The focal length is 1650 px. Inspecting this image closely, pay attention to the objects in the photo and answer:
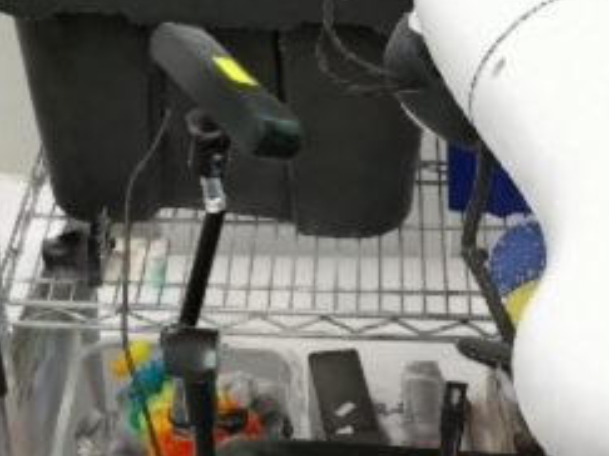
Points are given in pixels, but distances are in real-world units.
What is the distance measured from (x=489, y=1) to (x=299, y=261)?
1.93 meters

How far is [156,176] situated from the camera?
5.117ft

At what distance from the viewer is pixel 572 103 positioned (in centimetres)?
81.3

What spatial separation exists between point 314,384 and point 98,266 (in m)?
0.69

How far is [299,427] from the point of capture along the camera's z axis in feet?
6.69

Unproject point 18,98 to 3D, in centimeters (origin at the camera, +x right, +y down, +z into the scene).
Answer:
(-46.0, -20.8, 262.6)

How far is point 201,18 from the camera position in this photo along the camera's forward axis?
1394 mm

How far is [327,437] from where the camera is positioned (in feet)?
6.70

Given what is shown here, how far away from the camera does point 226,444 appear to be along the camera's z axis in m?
1.28

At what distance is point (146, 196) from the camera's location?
155.8cm

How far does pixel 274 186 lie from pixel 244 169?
3.5 centimetres

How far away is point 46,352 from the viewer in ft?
6.78

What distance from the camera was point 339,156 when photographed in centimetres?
150.8

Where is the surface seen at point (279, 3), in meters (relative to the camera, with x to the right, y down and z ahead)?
(-0.021, -0.189, 1.385)

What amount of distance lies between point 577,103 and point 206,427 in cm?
34.7

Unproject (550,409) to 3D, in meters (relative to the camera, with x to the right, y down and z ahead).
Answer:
(0.105, 0.078, 0.718)
